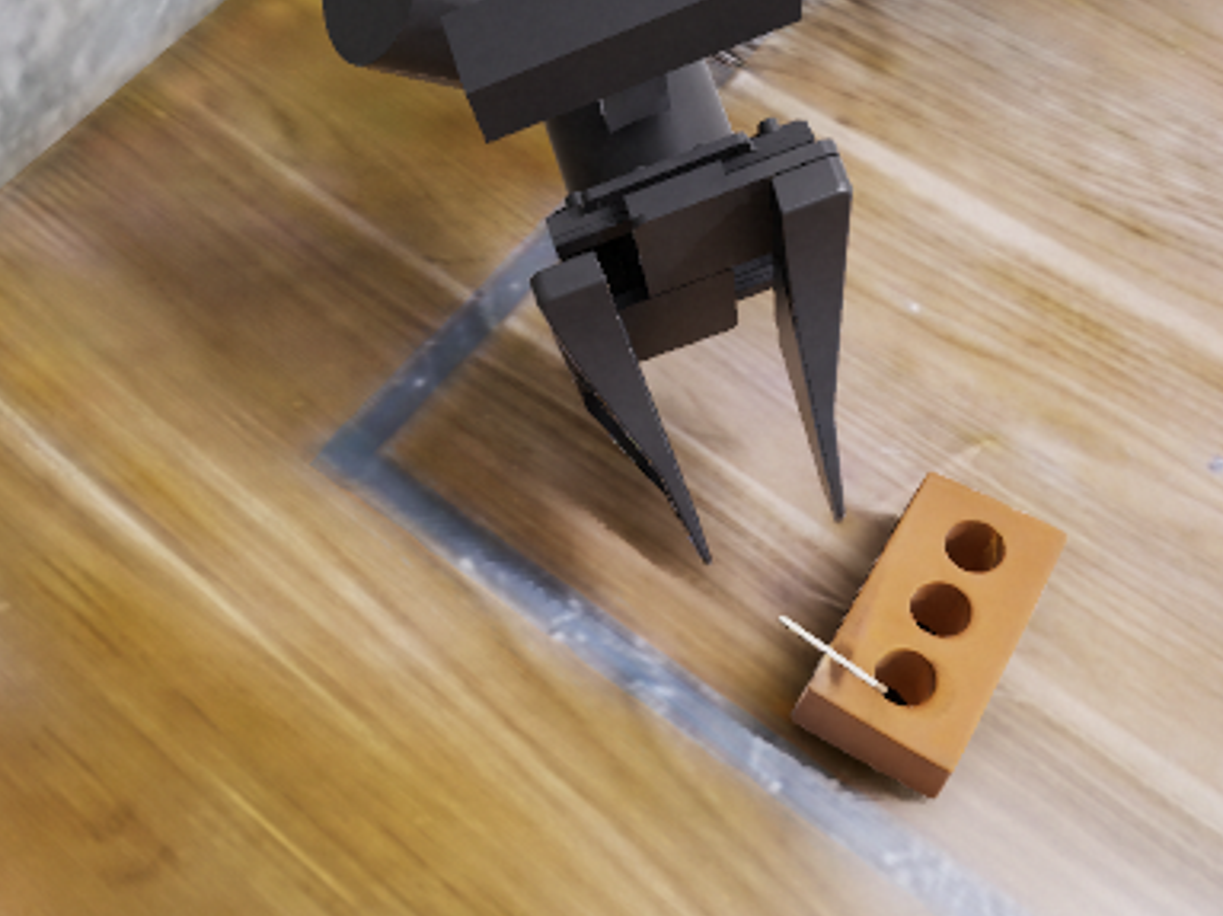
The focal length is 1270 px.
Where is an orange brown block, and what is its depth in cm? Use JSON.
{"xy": [953, 547], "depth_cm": 47.6}
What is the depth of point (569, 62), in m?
0.331
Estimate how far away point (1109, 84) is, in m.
0.581
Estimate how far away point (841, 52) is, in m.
0.599
